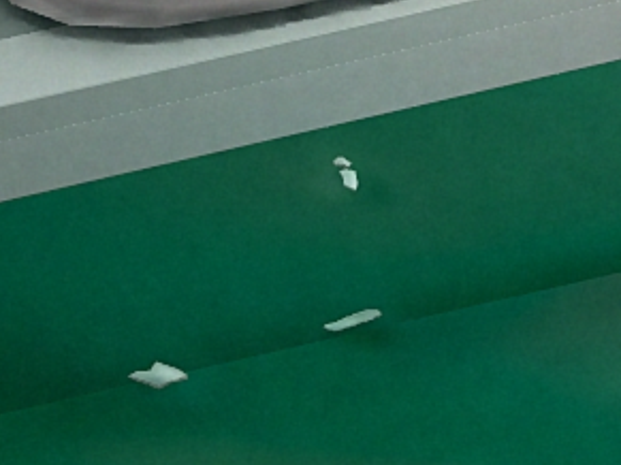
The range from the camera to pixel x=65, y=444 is 1.54 metres.
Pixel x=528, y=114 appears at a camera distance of 1.61 metres.
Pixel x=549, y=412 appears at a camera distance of 1.54 metres.
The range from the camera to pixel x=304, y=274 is 1.57 metres.
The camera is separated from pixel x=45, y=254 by 1.58 metres.
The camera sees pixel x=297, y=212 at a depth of 1.59 metres.
